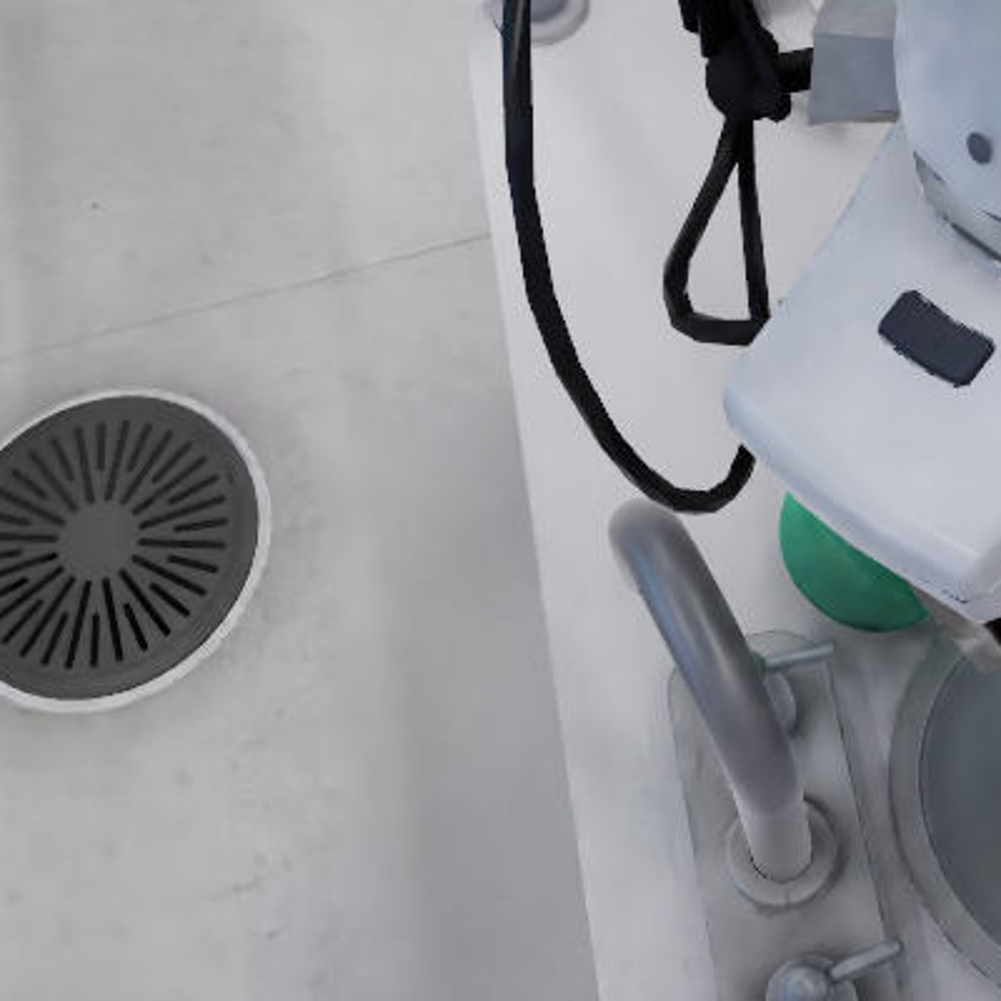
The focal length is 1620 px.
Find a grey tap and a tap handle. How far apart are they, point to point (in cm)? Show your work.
Grey tap: pixel (714, 634), depth ≈ 41.7 cm
Tap handle: pixel (794, 982), depth ≈ 47.3 cm
Offset in the image plane ≈ 10.9 cm
Depth offset = 47.3 - 41.7 = 5.6 cm
Distance = sqrt(offset in the image plane^2 + depth offset^2) = sqrt(10.9^2 + 5.6^2) = 12.3 cm
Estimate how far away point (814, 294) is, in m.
0.281
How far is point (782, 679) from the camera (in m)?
0.541
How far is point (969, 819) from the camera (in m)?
0.595
